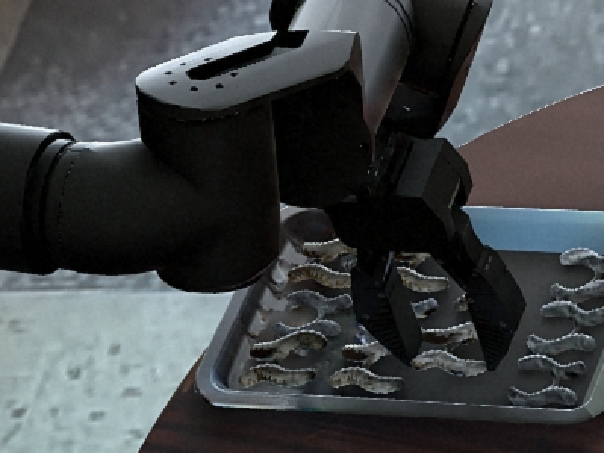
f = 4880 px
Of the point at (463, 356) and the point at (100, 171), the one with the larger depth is the point at (463, 356).
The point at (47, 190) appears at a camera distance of 2.80 m.
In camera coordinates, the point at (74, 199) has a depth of 2.79 m.
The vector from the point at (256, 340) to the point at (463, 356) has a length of 0.16 m.
